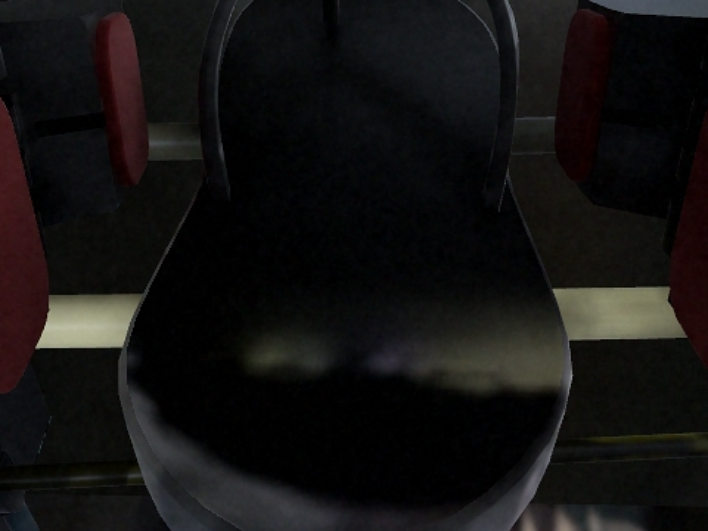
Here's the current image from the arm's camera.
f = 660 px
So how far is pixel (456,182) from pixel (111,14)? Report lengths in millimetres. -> 83
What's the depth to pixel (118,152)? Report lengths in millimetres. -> 134
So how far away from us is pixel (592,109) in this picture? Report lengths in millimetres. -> 132
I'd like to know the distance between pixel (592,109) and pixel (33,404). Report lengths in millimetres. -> 484
